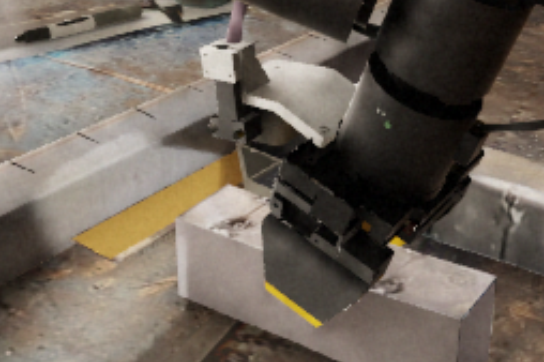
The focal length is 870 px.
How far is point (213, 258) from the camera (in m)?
0.482
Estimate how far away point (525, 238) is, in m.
0.553
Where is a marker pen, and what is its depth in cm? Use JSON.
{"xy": [76, 24], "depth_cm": 83.1}
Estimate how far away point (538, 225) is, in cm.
54.5
